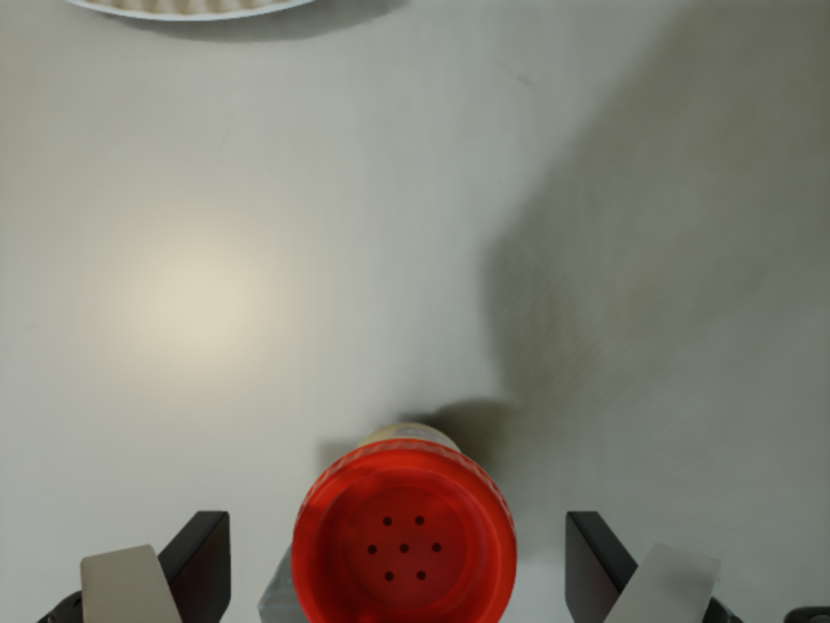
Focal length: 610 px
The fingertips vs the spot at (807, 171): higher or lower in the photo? lower
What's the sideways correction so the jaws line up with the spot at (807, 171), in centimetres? right by 12.2 centimetres
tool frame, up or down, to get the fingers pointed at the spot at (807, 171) up
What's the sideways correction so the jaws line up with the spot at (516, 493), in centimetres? right by 3.5 centimetres
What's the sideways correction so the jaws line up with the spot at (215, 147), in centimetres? left by 5.8 centimetres
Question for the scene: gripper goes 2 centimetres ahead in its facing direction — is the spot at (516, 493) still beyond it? yes
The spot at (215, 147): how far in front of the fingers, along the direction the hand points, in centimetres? 4.7 centimetres
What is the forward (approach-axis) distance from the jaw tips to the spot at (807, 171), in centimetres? 4.3 centimetres
